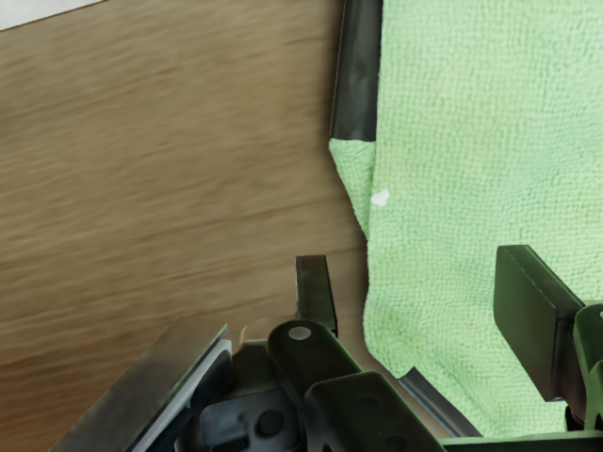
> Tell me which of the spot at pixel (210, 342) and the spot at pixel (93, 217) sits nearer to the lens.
the spot at pixel (210, 342)
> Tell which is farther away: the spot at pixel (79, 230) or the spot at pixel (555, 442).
the spot at pixel (79, 230)
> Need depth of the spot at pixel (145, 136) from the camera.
21.5 centimetres
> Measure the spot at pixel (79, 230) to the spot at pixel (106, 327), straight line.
3.7 centimetres
